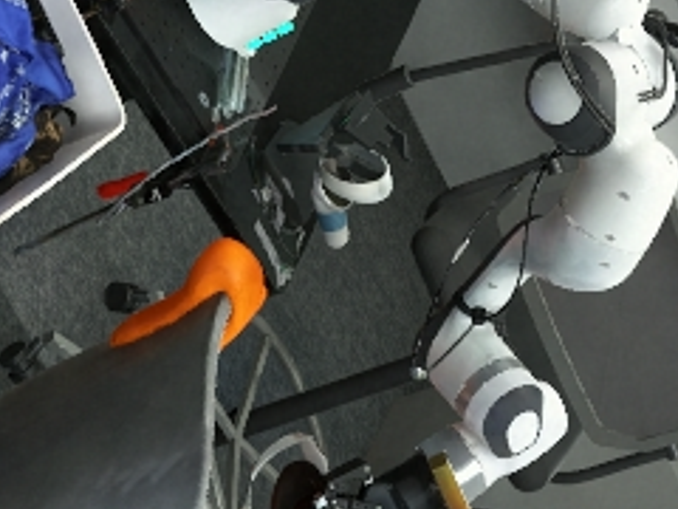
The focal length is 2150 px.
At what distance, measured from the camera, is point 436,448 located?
8.478 ft

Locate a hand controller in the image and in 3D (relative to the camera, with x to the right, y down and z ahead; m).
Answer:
(340, 196), at (0.002, -0.072, 2.672)

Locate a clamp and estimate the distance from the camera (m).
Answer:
(182, 176), 2.566 m

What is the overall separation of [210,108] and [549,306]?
1.041m

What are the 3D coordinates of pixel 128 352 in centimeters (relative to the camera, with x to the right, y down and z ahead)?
(-24.4, 11.3, 248.9)

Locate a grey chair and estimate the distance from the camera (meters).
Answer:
(49,476), 2.433 meters

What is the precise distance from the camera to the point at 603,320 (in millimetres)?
3458

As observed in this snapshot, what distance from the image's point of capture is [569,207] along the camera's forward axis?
7.933 ft

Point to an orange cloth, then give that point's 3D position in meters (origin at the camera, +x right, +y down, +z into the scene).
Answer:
(213, 275), at (-0.142, 0.024, 2.439)

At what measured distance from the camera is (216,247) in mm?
2451

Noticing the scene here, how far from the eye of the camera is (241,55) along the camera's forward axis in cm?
269.9

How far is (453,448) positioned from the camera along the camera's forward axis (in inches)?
101.59

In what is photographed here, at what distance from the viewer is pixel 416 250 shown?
349.7 centimetres

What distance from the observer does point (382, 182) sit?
2.683 metres

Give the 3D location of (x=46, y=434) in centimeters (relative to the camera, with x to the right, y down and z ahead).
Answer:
(-33.8, 20.8, 247.7)
